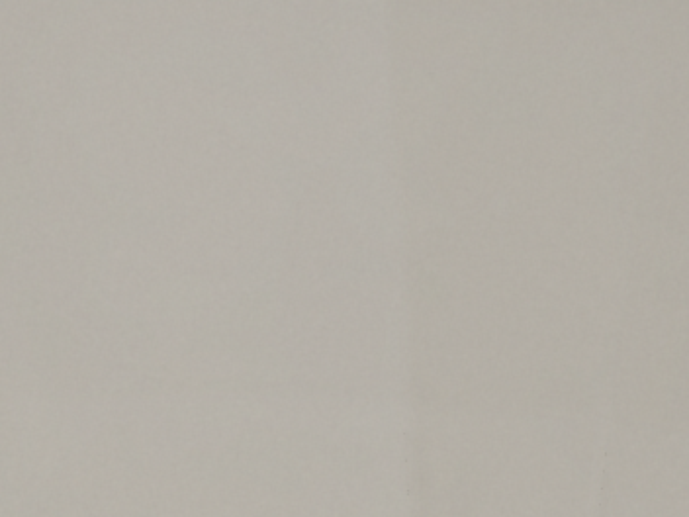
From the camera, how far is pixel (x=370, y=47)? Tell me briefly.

Approximately 380 millimeters.

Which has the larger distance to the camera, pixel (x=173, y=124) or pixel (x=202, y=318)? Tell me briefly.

Pixel (x=202, y=318) is further.

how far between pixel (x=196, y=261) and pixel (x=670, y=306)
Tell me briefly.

Around 164 millimeters, point to point.

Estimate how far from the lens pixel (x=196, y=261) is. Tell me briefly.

Roughly 450 millimeters from the viewpoint.

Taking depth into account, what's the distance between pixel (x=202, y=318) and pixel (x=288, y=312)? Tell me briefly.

Looks like 33 millimeters.

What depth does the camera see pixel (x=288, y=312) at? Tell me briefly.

Roughly 465 millimeters from the viewpoint.

